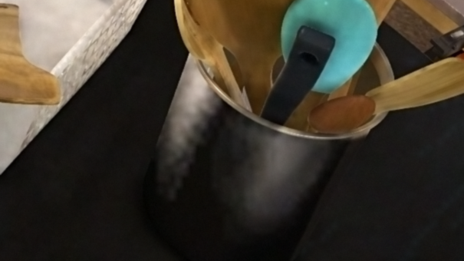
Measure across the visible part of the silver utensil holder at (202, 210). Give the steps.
Real size ≈ 12.9 cm
Edge pixels: (155, 146), (331, 198)
Size in pixels = √((331 - 155)² + (198 - 146)²) = 184 px
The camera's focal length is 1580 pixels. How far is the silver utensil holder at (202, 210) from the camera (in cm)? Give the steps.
Distance = focal length × real size / size in pixels = 1580 × 12.9 / 184 = 110.8 cm
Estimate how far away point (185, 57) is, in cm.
128.6
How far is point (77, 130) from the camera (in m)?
1.185
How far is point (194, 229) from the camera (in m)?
1.107
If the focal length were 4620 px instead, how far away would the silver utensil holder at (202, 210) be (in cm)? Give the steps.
Distance = focal length × real size / size in pixels = 4620 × 12.9 / 184 = 323.9 cm
